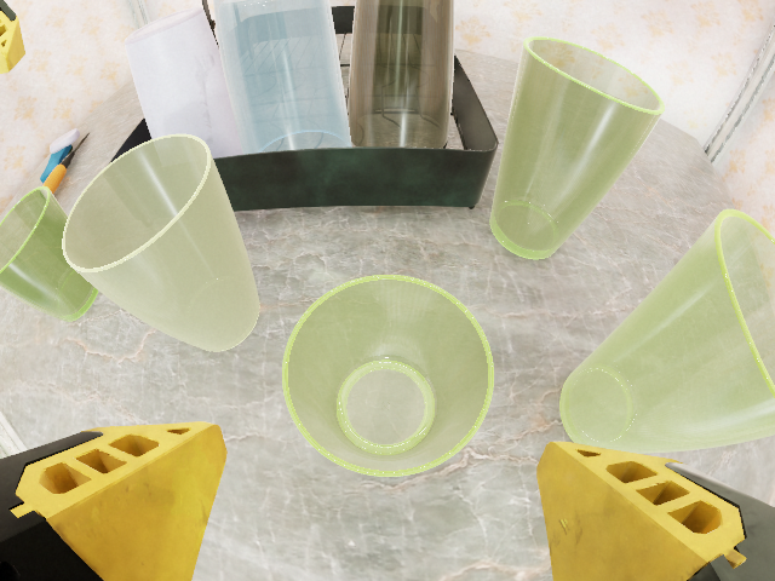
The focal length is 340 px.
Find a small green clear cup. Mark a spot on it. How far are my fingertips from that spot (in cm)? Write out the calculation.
Where the fingertips would meet: pixel (379, 458), depth ≈ 8.5 cm
Small green clear cup: pixel (382, 378), depth ≈ 18.3 cm
Ahead = object depth - fingertip depth = 18.3 - 8.5 = 9.8 cm
Right of the fingertips ≈ -0.1 cm
Down from the fingertips ≈ 0.2 cm
Distance = √(ahead² + right² + down²) = √(9.8² + (-0.1)² + 0.2²) = 9.8 cm
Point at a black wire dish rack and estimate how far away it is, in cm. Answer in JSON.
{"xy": [406, 165], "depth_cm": 19.2}
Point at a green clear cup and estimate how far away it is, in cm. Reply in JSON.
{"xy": [603, 102], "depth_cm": 11.0}
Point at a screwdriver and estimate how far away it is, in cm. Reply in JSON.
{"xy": [61, 173], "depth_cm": 28.7}
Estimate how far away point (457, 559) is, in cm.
13.7
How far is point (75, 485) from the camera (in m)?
0.040
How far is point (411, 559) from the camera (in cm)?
13.7
